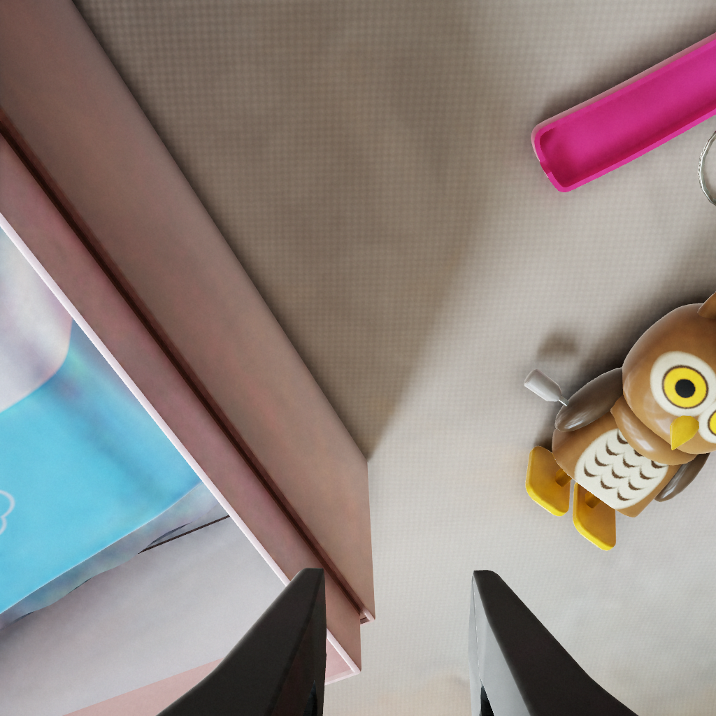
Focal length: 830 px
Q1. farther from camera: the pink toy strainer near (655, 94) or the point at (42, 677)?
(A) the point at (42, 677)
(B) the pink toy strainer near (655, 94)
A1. (A)

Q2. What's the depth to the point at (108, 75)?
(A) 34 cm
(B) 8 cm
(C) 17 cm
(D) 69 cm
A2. (C)

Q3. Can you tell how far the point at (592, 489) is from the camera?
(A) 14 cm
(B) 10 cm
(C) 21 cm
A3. (C)

